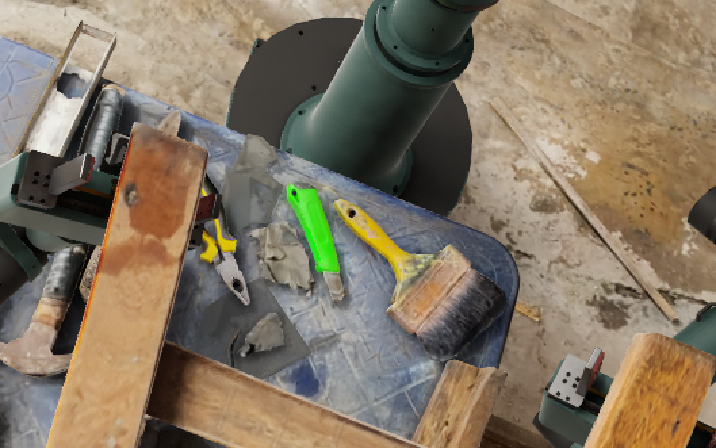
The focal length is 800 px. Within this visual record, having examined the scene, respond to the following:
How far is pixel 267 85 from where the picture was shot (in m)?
1.496

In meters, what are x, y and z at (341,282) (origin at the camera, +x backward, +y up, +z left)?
(-0.954, -0.069, 0.020)

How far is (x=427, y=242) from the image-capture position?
101.4 cm

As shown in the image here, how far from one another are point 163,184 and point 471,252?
0.576 meters

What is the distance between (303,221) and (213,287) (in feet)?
0.442

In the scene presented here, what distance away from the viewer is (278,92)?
4.911 feet

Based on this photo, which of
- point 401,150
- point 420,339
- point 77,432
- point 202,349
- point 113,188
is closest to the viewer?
point 77,432

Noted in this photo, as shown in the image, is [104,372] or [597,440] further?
[597,440]

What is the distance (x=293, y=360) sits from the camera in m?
0.917

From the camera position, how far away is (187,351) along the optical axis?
542 mm

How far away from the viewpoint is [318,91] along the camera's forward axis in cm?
152.1

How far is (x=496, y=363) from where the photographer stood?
3.233ft

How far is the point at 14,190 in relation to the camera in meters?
0.559

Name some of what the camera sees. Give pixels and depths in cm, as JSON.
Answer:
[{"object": "yellow handled paint brush", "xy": [422, 301], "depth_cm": 96.2}, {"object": "crumpled grey-beige scrap", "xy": [282, 242], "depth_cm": 95.8}]

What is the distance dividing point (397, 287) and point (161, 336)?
48.8cm

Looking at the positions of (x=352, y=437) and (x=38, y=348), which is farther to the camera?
(x=38, y=348)

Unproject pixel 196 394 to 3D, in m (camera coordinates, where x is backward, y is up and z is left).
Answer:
(-0.535, -0.115, 0.109)

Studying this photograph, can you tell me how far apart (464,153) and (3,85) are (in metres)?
0.887
